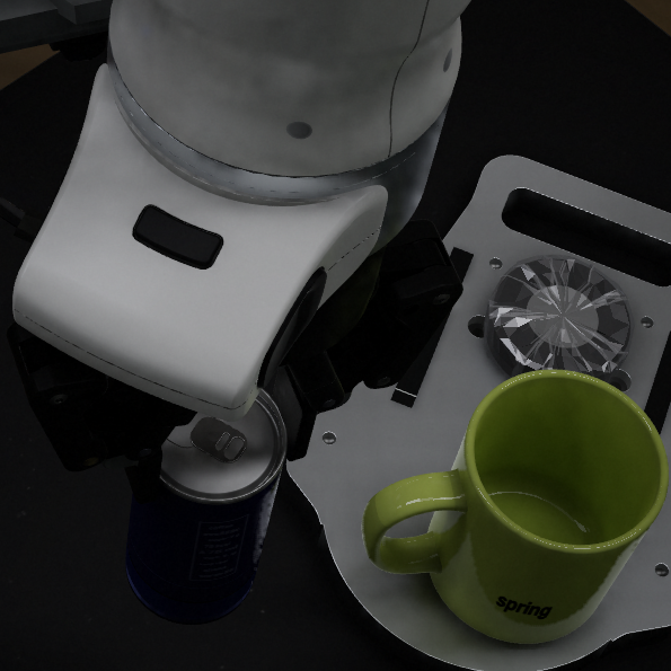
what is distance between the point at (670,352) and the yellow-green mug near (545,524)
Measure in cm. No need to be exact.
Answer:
12
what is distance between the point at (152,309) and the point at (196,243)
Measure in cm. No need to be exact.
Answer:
2
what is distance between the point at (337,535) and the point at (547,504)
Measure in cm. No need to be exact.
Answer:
10
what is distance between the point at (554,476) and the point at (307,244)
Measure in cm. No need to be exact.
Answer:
45
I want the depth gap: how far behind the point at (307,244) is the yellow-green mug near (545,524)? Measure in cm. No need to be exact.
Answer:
42
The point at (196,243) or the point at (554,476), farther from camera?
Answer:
point at (554,476)
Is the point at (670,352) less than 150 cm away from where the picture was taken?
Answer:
yes
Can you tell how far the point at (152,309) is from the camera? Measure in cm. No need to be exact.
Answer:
49
